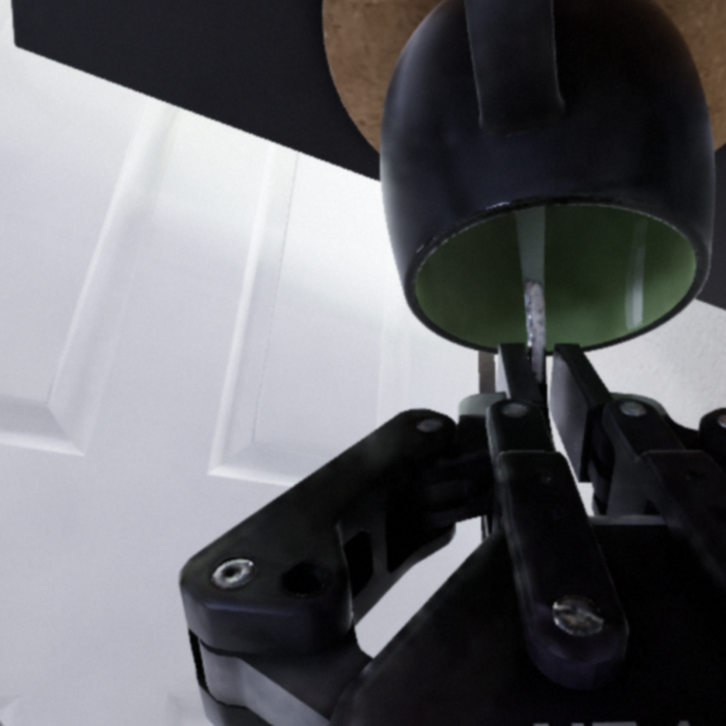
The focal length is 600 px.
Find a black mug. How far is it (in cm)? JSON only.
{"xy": [511, 87], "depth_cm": 13.2}
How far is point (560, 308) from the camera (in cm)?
22.4
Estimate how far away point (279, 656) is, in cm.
8.0
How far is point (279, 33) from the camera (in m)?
0.23
